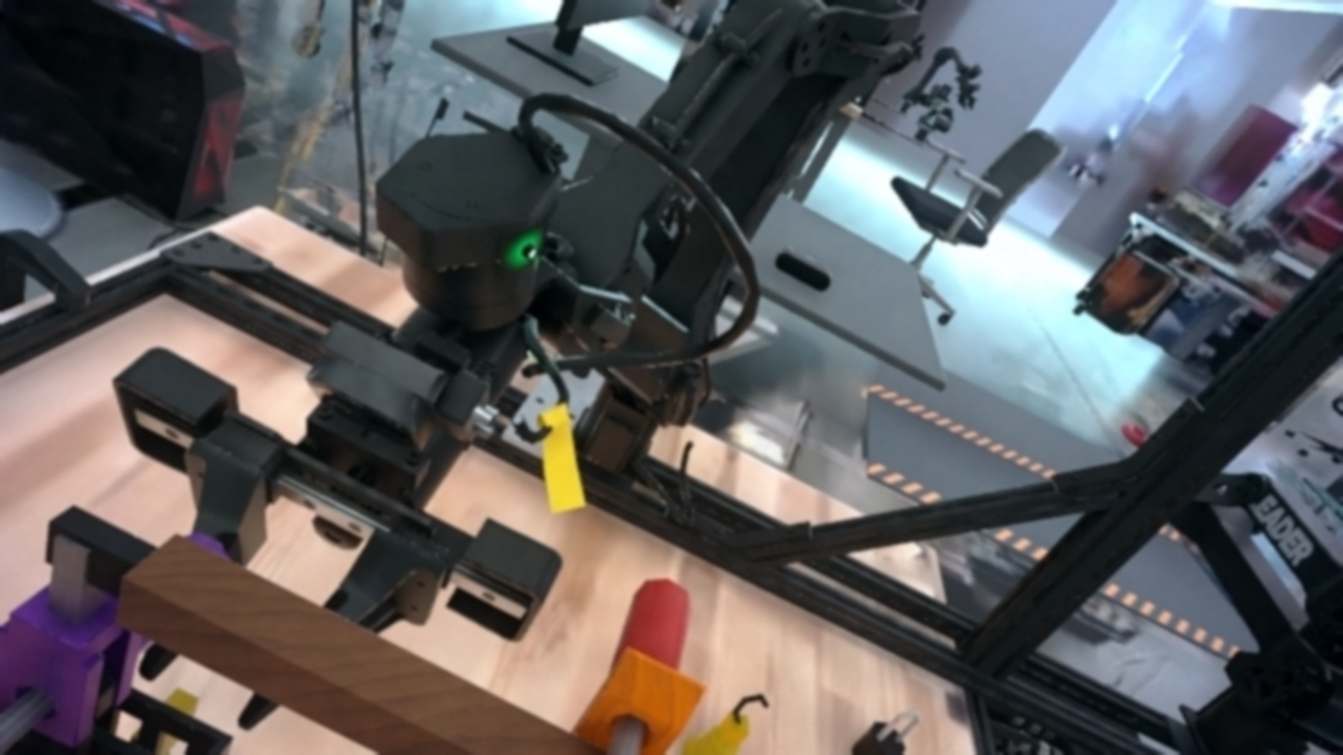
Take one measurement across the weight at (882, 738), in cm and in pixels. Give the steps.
True span ≈ 4.4 cm
Opposite edges: (851, 748), (912, 730)
Span in pixels = √((912 - 851)² + (748 - 730)²) = 64 px
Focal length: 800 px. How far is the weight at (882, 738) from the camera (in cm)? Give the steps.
Distance from the camera = focal length × true span / span in pixels = 800 × 4.4 / 64 = 55.0 cm
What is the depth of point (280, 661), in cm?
15.2
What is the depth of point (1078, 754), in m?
0.676
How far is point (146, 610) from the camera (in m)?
0.152
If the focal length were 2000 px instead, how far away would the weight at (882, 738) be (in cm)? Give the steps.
Distance from the camera = focal length × true span / span in pixels = 2000 × 4.4 / 64 = 137.5 cm
